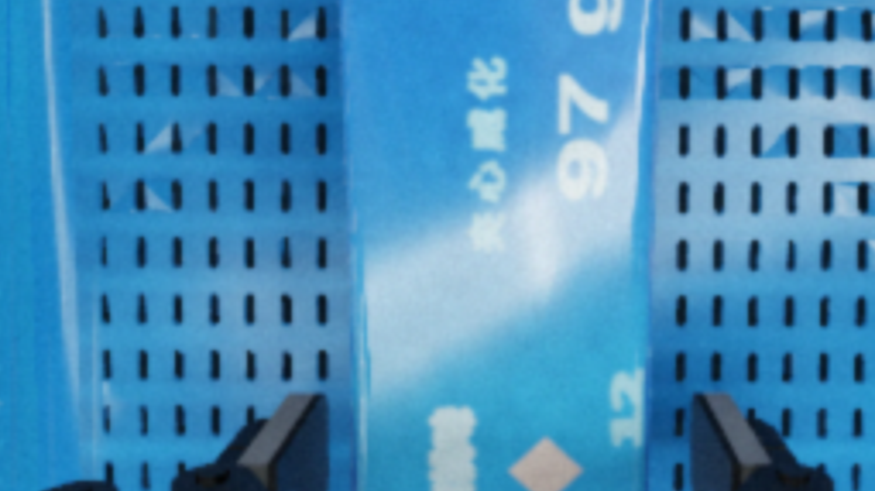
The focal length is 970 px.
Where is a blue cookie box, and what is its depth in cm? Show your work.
Location: (516, 73)
Edge pixels: (346, 221), (654, 221)
Apparent size = 654 - 346 = 308 px
Actual size ≈ 5.0 cm
Depth = focal length · actual size / apparent size = 970 · 5.0 / 308 = 15.7 cm
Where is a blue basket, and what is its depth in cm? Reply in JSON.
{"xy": [42, 207], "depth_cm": 19.9}
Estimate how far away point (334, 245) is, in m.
0.202
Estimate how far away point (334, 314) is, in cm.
20.3
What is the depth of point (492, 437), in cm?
16.0
